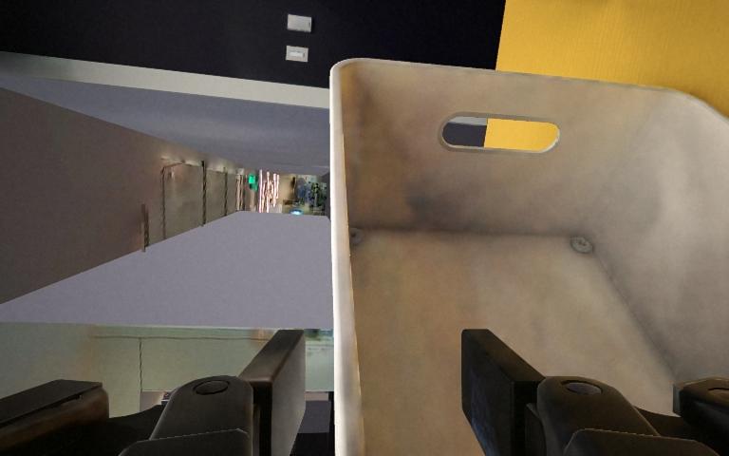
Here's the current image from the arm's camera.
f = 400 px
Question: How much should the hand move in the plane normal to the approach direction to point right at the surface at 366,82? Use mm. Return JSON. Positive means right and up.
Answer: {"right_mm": -3, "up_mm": 144}

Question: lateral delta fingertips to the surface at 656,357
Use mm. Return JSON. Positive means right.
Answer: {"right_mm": 230}

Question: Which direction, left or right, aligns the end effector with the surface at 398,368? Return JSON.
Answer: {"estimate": "right"}

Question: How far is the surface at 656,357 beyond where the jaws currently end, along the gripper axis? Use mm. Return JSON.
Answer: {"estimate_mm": 216}

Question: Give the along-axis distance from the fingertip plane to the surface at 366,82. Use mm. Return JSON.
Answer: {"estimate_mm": 191}

